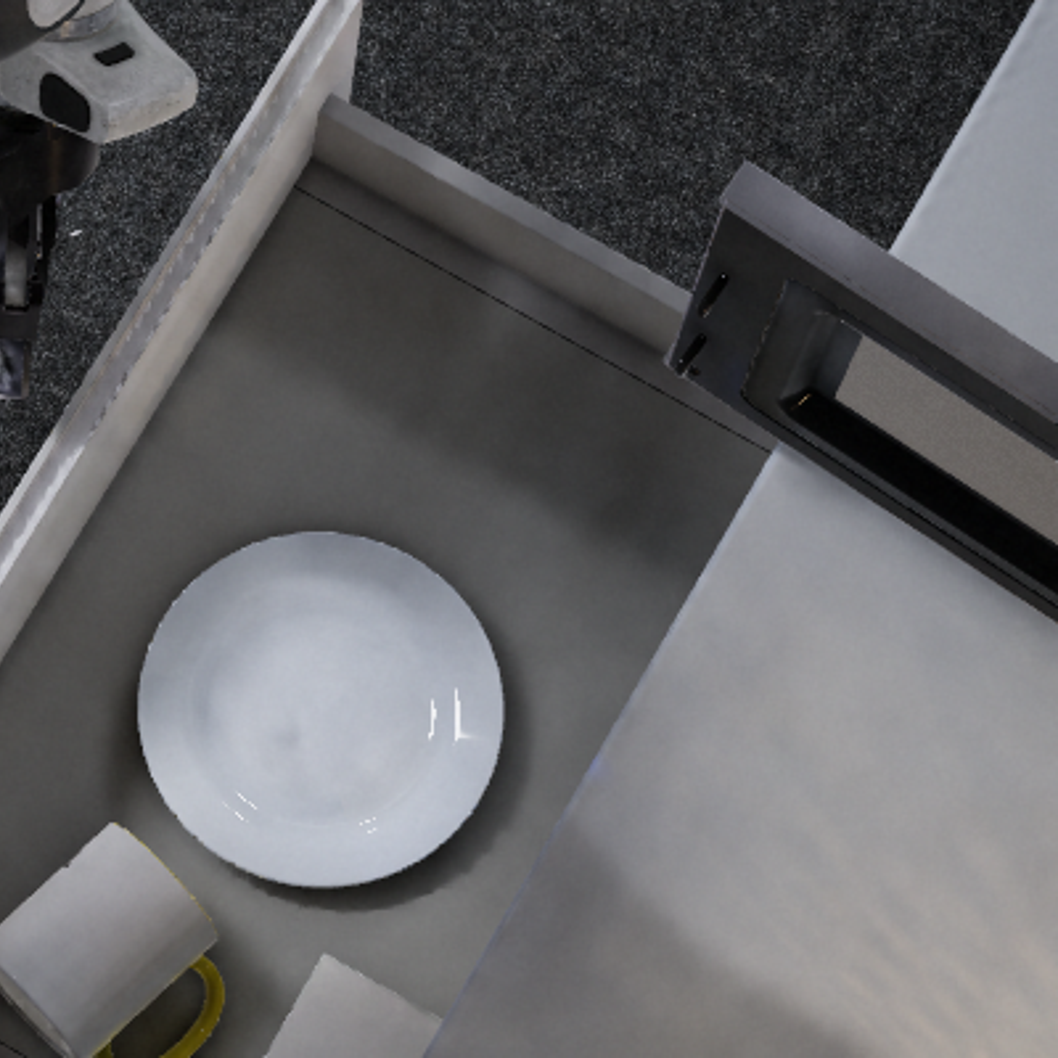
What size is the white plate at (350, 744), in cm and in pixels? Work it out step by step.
True size ~ 18.9 cm
Edge pixels: (193, 581), (449, 838)
Apparent size = sqrt((449 - 193)**2 + (838 - 581)**2) = 363 px
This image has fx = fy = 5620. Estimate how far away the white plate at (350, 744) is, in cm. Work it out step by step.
Depth = focal length * true size / apparent size = 5620 * 18.9 / 363 = 292.6 cm
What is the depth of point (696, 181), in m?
3.753
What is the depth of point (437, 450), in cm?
296.3
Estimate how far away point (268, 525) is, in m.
2.949
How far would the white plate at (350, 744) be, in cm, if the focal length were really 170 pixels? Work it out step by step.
Depth = focal length * true size / apparent size = 170 * 18.9 / 363 = 8.9 cm
